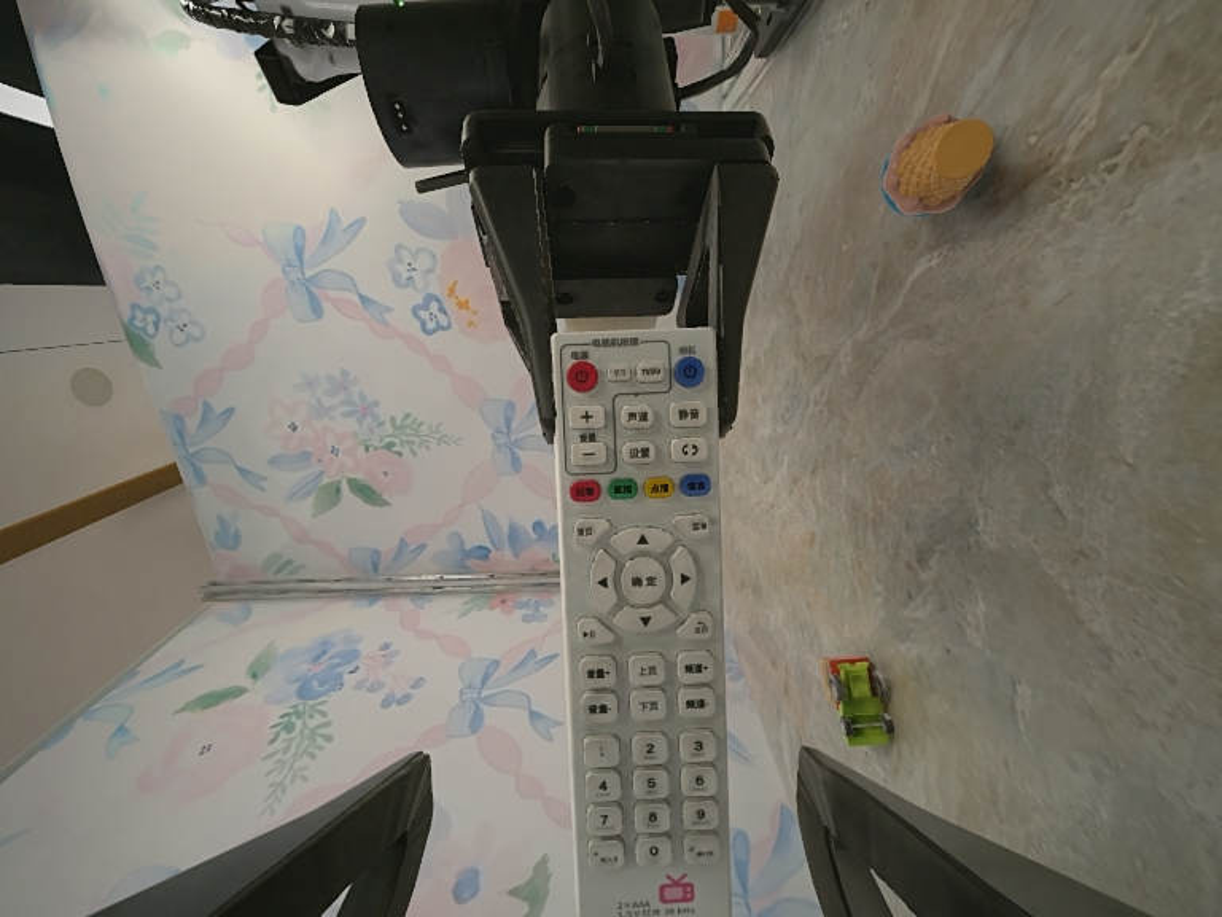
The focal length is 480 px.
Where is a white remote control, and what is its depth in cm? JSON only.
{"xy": [665, 817], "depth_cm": 14.0}
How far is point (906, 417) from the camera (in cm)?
27.9
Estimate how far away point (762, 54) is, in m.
0.47
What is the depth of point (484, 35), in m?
0.19
